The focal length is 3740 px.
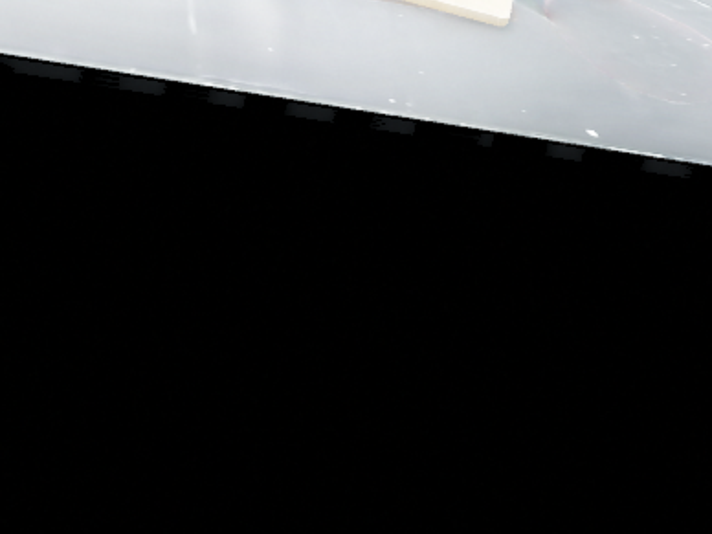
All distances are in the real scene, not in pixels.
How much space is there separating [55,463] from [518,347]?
469 millimetres

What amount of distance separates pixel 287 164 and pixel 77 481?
0.41 meters

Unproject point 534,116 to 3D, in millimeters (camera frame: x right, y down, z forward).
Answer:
(171, -143, 3568)

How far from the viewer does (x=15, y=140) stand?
3.48m

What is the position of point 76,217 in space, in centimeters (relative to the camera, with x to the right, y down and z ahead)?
(-26.4, -4.7, 353.2)

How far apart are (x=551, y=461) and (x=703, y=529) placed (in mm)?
187

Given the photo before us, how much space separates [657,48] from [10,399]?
73.5 centimetres

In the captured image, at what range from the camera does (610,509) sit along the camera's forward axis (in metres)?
3.79

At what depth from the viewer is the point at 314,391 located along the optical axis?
12.047 feet

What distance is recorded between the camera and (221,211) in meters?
3.54

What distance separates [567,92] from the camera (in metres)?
3.62

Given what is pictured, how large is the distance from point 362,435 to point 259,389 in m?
0.12

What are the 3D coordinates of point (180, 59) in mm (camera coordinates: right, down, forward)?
(-164, -194, 3495)

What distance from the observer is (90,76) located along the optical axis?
3.45 meters

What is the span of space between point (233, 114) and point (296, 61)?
9.8cm

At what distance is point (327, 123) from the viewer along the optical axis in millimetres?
3502

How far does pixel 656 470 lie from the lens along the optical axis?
12.364ft

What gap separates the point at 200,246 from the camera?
3.56 meters
